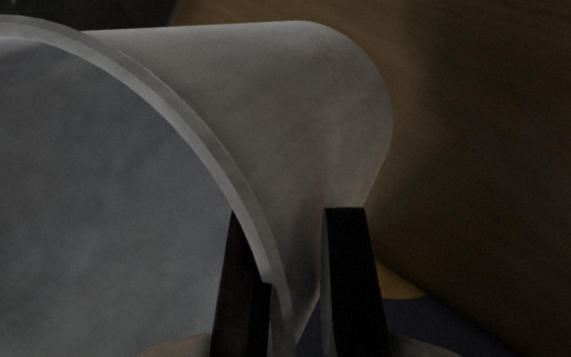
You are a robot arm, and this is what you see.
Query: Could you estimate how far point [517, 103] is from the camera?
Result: 7.2 inches
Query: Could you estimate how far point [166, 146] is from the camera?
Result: 7.1 inches
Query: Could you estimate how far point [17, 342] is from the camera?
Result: 5.2 inches
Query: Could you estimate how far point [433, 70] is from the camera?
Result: 8.0 inches
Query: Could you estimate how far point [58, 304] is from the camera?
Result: 5.6 inches
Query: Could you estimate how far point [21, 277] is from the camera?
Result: 5.5 inches
